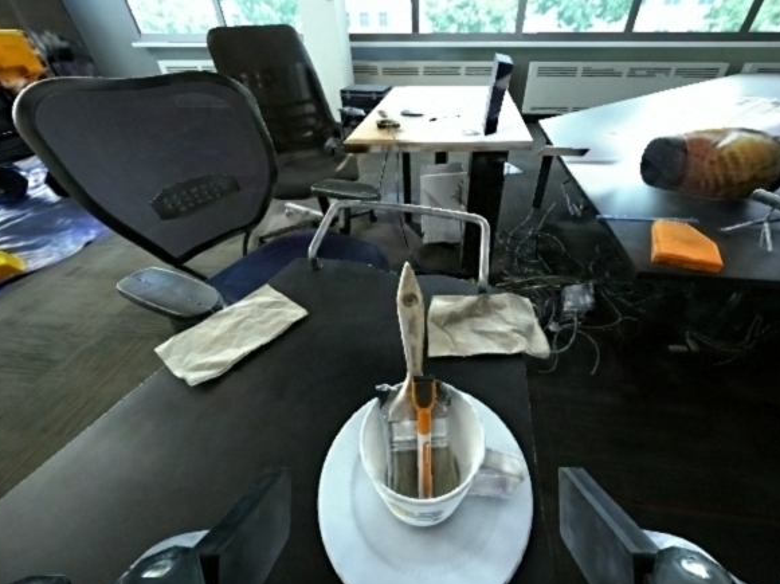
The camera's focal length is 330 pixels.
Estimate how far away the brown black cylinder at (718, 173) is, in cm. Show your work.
Real size ≈ 22.8 cm
Edge pixels: (718, 126), (718, 200)
Size in the image = 200 - 126 = 74 px
Distance from the camera = focal length * real size / size in the image = 330 * 22.8 / 74 = 101.7 cm
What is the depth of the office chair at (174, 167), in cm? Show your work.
Real size ≈ 53.0 cm
Edge pixels: (95, 217), (260, 114)
Size in the image = sqrt((260 - 95)^2 + (217 - 114)^2) = 195 px
Distance from the camera = focal length * real size / size in the image = 330 * 53.0 / 195 = 89.7 cm
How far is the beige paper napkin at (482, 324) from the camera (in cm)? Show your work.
Real size ≈ 15.9 cm
Edge pixels: (427, 324), (539, 325)
Size in the image = sqrt((539 - 427)^2 + (325 - 324)^2) = 112 px
Distance from the camera = focal length * real size / size in the image = 330 * 15.9 / 112 = 46.8 cm
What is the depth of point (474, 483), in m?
0.283
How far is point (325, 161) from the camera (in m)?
1.674
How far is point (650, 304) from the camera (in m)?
1.501
